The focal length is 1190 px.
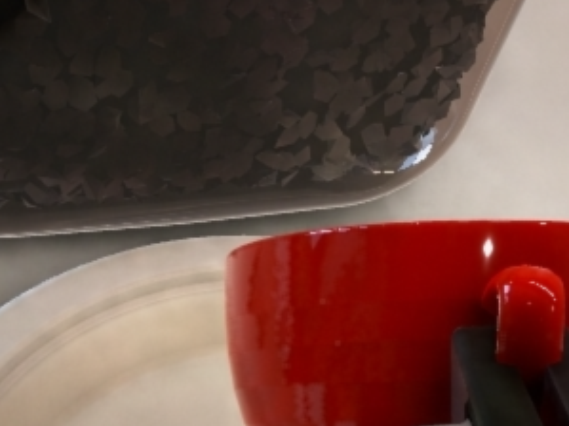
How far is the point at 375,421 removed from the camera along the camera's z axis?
180mm

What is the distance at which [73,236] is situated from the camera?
1.190 feet

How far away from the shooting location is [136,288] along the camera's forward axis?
32.9 centimetres

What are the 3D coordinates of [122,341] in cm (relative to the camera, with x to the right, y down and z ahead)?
(-4.4, 3.5, 32.8)

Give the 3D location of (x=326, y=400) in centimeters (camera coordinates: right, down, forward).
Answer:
(0.6, 2.9, 18.4)

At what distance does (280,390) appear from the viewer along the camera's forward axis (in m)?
0.192

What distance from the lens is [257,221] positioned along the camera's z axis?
1.264ft

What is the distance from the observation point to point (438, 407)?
0.176 meters

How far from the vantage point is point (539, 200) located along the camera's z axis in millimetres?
427

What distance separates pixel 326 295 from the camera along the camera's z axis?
18.4 cm

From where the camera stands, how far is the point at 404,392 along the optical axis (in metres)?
0.177

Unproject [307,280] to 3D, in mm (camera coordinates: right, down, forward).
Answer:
(4, 11, 187)
